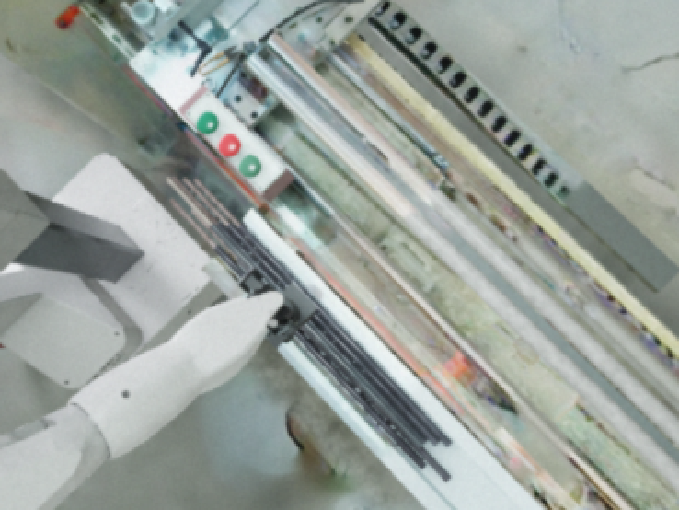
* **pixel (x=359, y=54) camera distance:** 1.47 m
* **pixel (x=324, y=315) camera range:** 1.32 m
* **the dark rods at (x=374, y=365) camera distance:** 1.30 m
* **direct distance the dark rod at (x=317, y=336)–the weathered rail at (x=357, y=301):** 0.16 m
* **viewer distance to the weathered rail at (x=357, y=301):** 1.43 m
